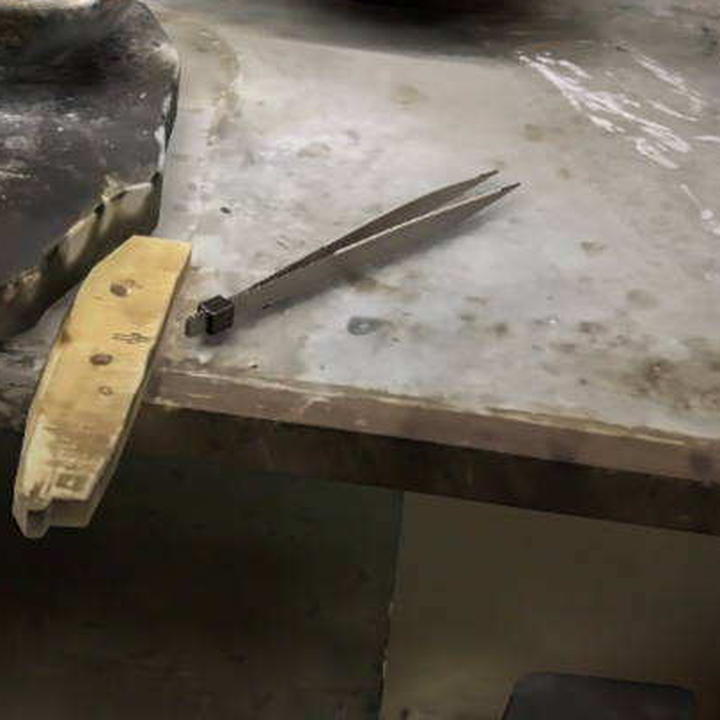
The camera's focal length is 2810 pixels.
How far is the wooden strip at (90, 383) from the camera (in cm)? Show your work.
Physical size ≈ 3.7 cm
Edges: (42, 366), (139, 401)
Apparent size = √((139 − 42)² + (401 − 366)²) = 103 px
Depth = focal length × physical size / apparent size = 2810 × 3.7 / 103 = 100.9 cm
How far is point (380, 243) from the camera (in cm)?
105.4
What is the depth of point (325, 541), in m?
1.094
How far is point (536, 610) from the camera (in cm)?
107.9
